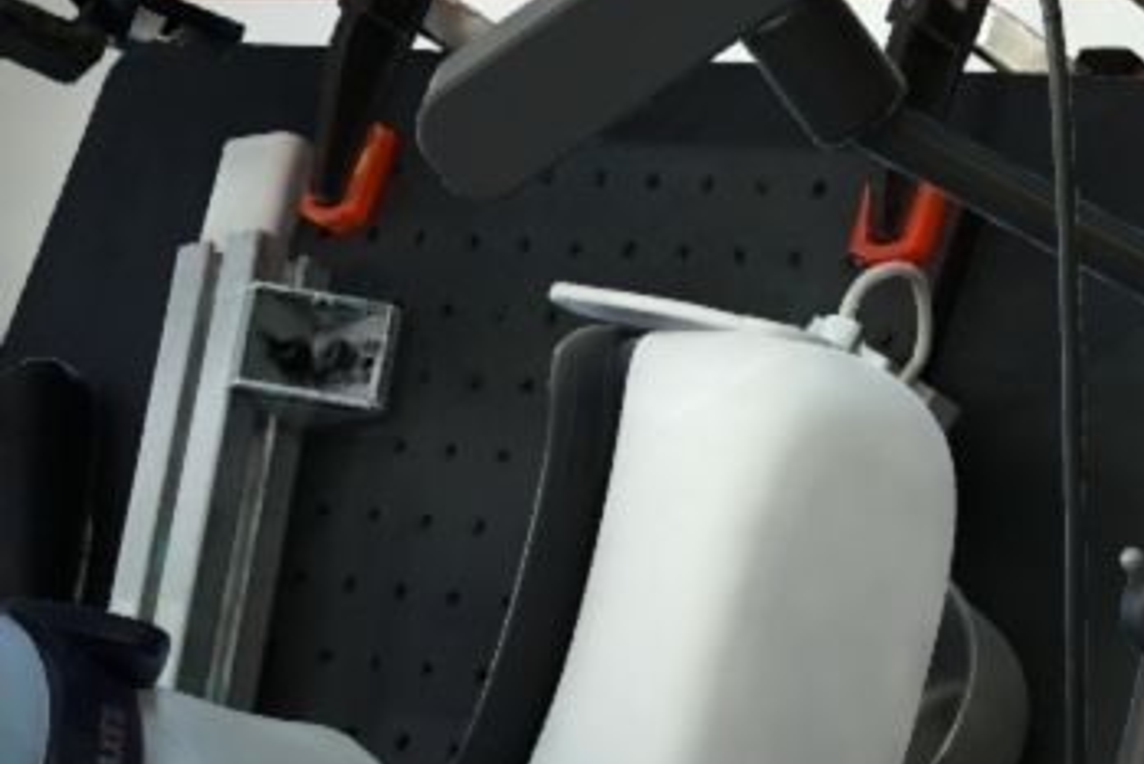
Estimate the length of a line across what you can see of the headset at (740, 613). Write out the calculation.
Physical span ≈ 12.2 cm
Opposite edges: (521, 561), (930, 659)
Span in the image = √((930 - 521)² + (659 - 561)²) = 421 px
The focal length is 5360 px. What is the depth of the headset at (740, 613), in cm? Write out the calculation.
Depth = focal length · physical span / span in the image = 5360 · 12.2 / 421 = 155.3 cm
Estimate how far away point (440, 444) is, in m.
1.808
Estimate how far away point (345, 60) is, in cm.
187.9
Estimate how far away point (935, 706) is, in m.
1.640
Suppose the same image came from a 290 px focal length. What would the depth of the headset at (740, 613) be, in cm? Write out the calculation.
Depth = focal length · physical span / span in the image = 290 · 12.2 / 421 = 8.4 cm
